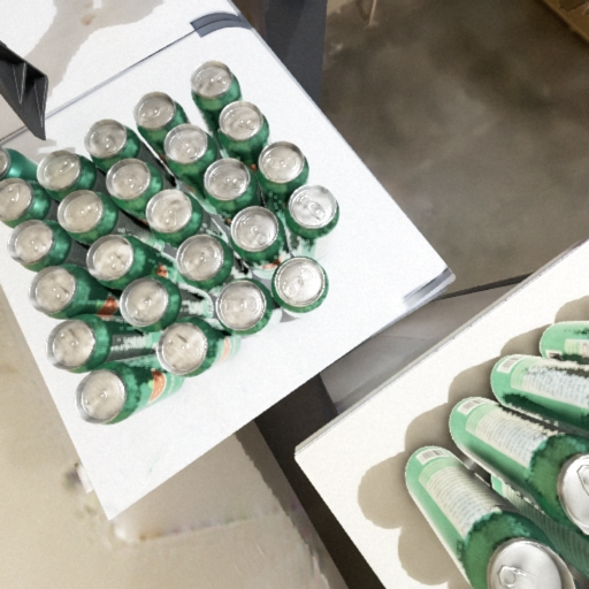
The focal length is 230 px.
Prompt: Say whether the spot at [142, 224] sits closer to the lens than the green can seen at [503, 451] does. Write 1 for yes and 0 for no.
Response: 0

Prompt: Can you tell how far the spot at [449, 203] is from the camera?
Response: 1.330 m

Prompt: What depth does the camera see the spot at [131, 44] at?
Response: 0.455 m

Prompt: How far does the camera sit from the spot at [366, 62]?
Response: 1.504 m

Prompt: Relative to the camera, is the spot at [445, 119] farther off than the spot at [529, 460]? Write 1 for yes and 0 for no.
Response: 1

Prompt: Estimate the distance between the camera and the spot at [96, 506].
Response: 0.385 m

